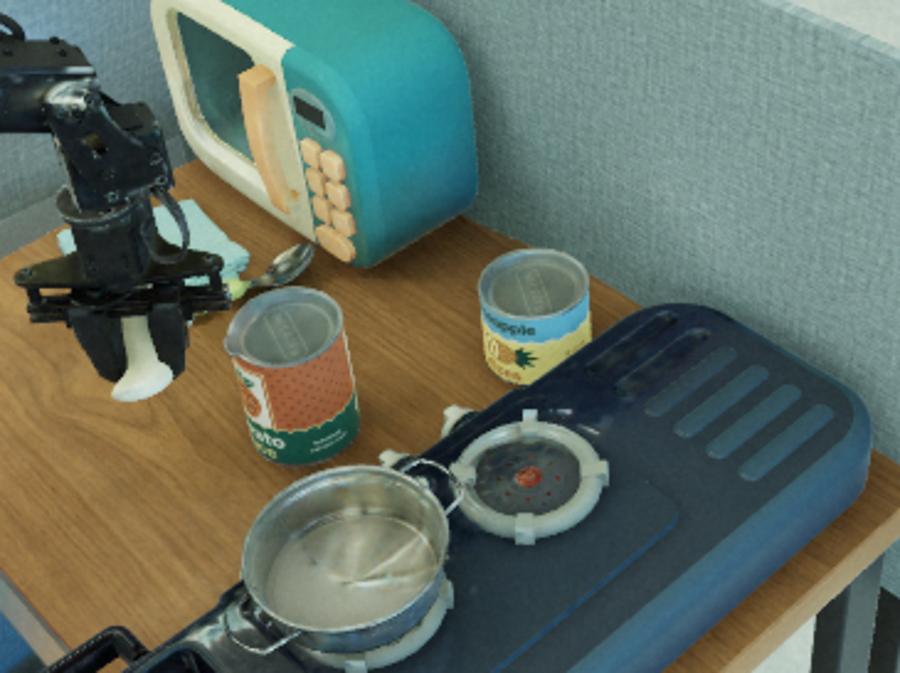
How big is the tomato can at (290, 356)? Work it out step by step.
True size ≈ 10.5 cm
Endpoints: (271, 291), (322, 463)
Size in pixels = √((322 − 271)² + (463 − 291)²) = 179 px
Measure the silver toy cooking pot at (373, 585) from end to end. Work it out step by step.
True size ≈ 9.9 cm
Endpoints: (241, 555), (446, 555)
Size in pixels = 446 − 241 = 205 px
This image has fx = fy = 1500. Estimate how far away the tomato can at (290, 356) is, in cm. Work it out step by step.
Distance from the camera = focal length × true size / size in pixels = 1500 × 10.5 / 179 = 88.0 cm
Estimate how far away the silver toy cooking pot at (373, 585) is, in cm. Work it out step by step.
Distance from the camera = focal length × true size / size in pixels = 1500 × 9.9 / 205 = 72.4 cm
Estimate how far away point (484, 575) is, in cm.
74.8
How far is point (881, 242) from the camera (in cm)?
78.0
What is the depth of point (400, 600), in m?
0.724
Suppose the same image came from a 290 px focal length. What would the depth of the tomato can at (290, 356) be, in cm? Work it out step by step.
Distance from the camera = focal length × true size / size in pixels = 290 × 10.5 / 179 = 17.0 cm
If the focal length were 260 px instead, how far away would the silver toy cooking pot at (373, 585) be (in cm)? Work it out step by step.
Distance from the camera = focal length × true size / size in pixels = 260 × 9.9 / 205 = 12.6 cm
